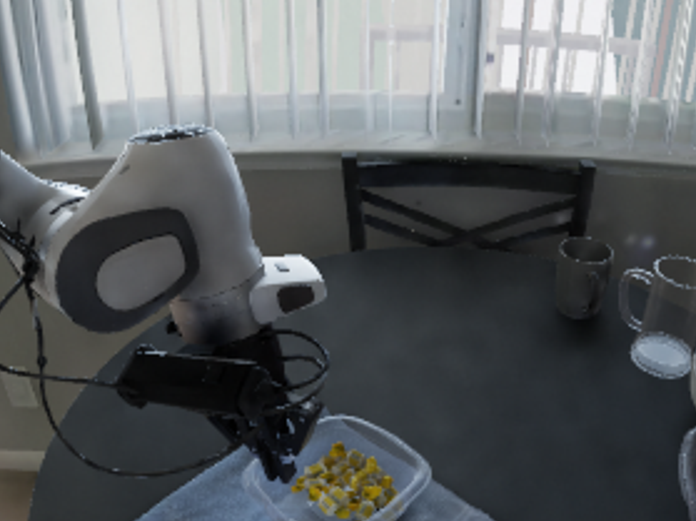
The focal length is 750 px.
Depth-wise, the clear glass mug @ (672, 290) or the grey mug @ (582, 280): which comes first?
The clear glass mug.
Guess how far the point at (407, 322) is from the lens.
44.8 inches.
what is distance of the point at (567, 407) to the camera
37.7 inches.
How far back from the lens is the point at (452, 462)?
34.4 inches.
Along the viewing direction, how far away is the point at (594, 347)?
42.3 inches.
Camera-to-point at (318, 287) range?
24.9 inches.
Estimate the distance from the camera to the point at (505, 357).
41.6 inches.
